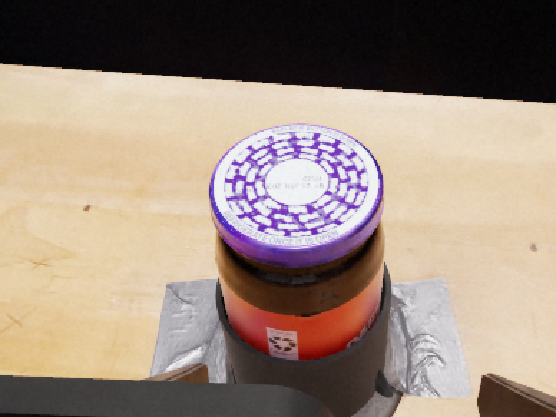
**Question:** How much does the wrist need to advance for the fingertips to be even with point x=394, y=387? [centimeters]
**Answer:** Point x=394, y=387 is 9.0cm ahead.

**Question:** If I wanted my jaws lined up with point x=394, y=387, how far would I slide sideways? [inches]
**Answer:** Approximately 1.0in to the right.

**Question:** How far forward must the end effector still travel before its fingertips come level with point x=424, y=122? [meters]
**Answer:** About 0.298m.

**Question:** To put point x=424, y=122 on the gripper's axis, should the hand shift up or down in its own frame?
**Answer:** It's down.

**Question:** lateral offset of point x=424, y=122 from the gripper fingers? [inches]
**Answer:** Close to 2.3in to the right.

